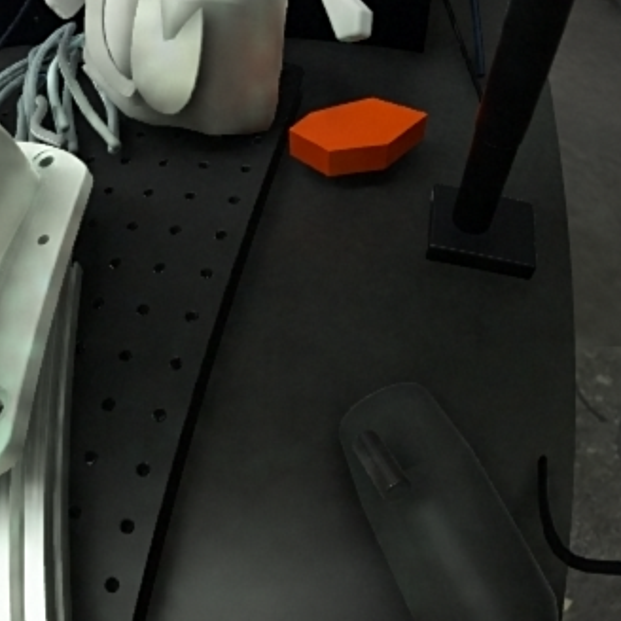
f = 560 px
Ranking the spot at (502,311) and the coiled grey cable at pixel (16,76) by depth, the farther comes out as the coiled grey cable at pixel (16,76).
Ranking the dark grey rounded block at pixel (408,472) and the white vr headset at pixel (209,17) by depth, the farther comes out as the white vr headset.
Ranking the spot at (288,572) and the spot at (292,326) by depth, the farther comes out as the spot at (292,326).
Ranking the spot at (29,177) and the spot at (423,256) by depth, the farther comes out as the spot at (423,256).
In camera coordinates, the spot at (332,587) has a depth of 8.2 inches.
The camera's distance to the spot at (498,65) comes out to 8.1 inches.
